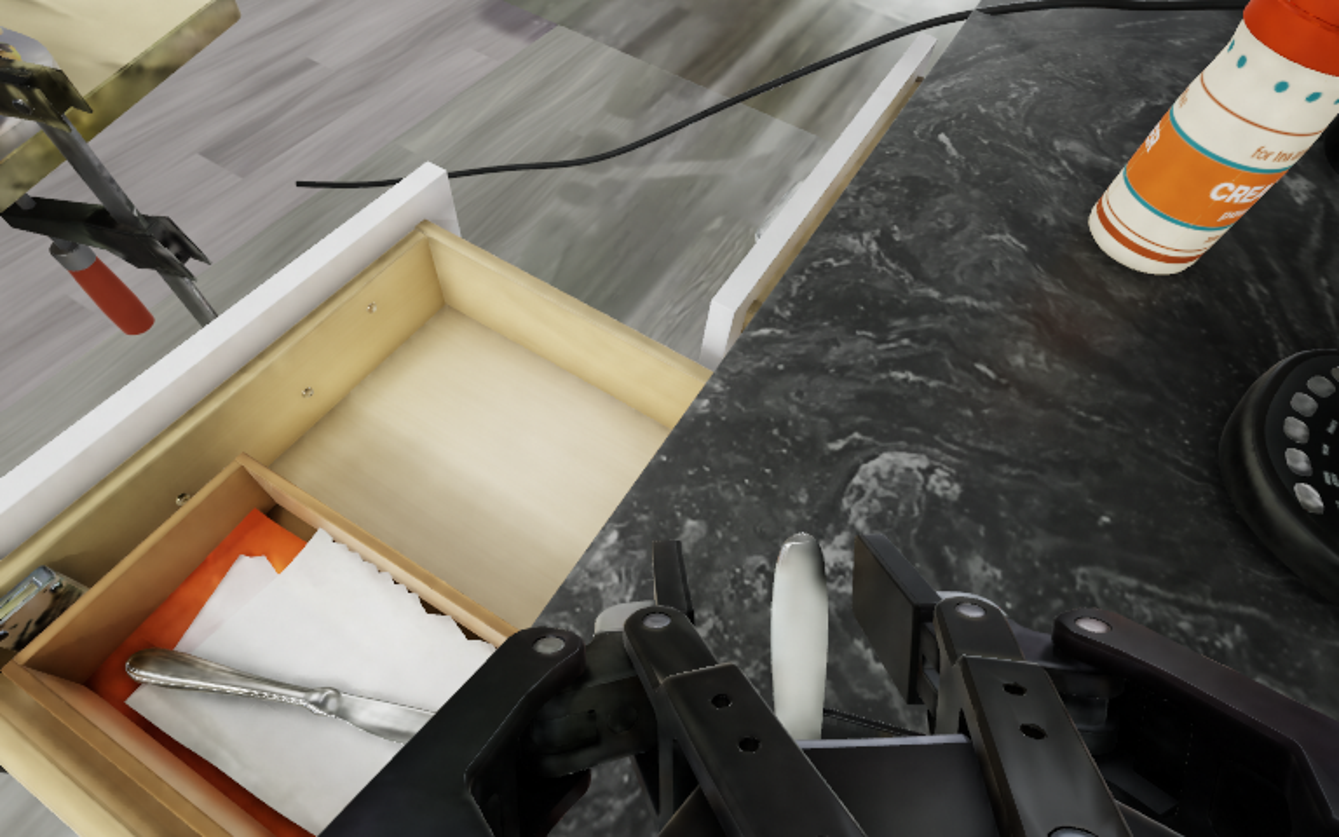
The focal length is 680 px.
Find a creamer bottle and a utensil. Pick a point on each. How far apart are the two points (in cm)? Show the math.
Creamer bottle: at (1228, 122), depth ≈ 36.2 cm
Utensil: at (790, 609), depth ≈ 16.3 cm
Gap across the image ≈ 33.7 cm
Depth gap = 36.2 - 16.3 = 19.9 cm
Distance = √(gap across the image² + depth gap²) = √(33.7² + 19.9²) = 39.1 cm
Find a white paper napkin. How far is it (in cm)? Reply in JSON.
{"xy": [325, 618], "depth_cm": 41.5}
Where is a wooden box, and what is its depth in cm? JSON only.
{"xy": [86, 647], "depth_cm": 37.3}
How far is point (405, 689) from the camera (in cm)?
39.8
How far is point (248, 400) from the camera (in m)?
0.431
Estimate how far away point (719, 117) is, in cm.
193.2
